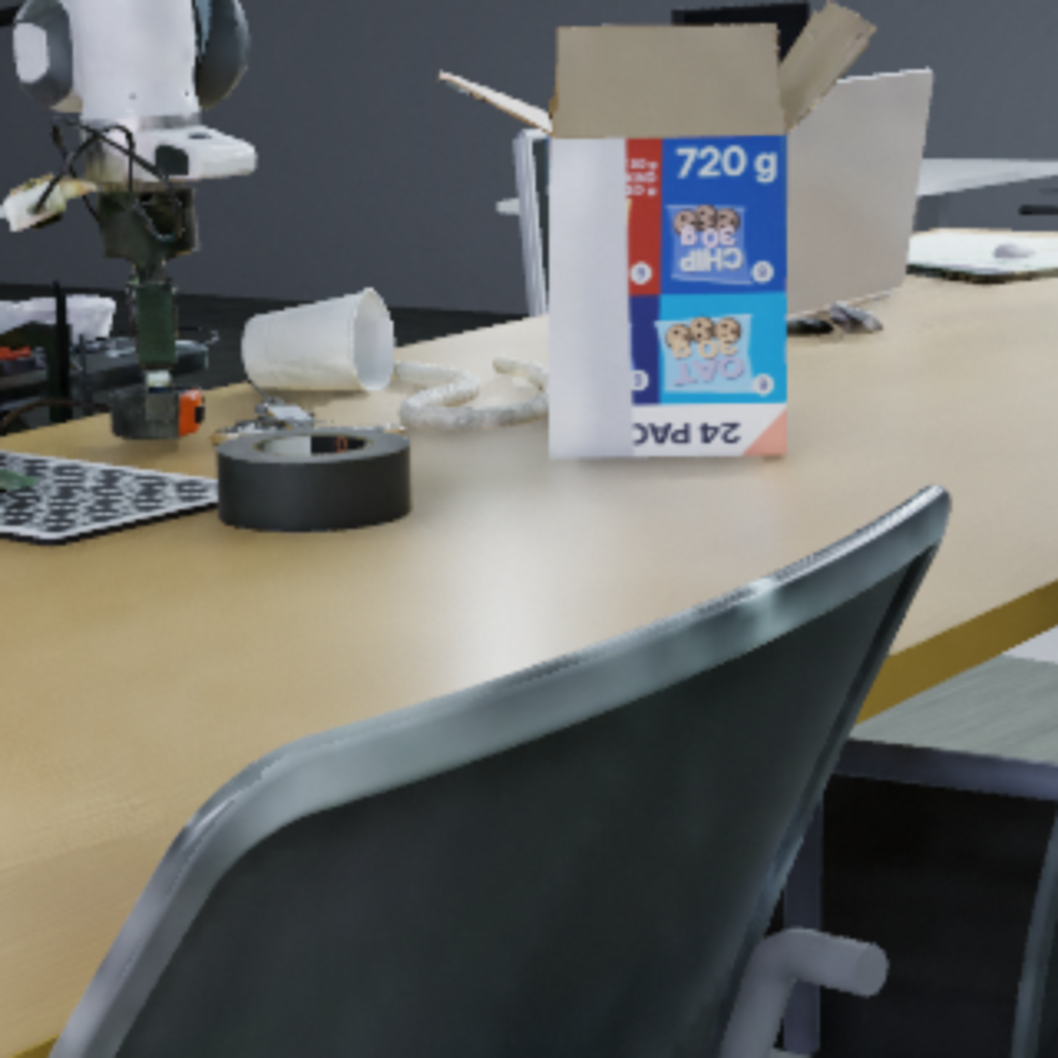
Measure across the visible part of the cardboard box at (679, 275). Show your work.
Physical size: about 29.9 cm
Edges: (655, 27), (697, 455)
Size in the image = sqrt((697 - 655)^2 + (455 - 27)^2) = 430 px
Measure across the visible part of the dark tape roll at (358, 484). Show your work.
Physical size: about 12.2 cm
Edges: (219, 479), (409, 479)
Size in the image = 409 - 219 = 190 px
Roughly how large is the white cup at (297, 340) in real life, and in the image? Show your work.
Physical size: about 13.0 cm
Edges: (241, 340), (392, 340)
Size in the image = 392 - 241 = 151 px
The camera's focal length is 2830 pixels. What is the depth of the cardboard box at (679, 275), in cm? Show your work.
Distance = focal length * physical size / size in the image = 2830 * 29.9 / 430 = 196.8 cm
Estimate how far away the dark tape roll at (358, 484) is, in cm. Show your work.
Distance = focal length * physical size / size in the image = 2830 * 12.2 / 190 = 181.7 cm
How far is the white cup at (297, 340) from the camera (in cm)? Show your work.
Distance = focal length * physical size / size in the image = 2830 * 13.0 / 151 = 243.6 cm
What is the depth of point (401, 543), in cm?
174.0
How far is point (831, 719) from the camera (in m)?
1.156
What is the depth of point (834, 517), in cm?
176.7
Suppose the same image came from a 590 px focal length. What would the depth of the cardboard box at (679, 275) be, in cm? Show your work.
Distance = focal length * physical size / size in the image = 590 * 29.9 / 430 = 41.0 cm
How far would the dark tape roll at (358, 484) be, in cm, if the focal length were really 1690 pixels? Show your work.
Distance = focal length * physical size / size in the image = 1690 * 12.2 / 190 = 108.5 cm
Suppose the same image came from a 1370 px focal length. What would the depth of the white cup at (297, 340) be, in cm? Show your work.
Distance = focal length * physical size / size in the image = 1370 * 13.0 / 151 = 117.9 cm
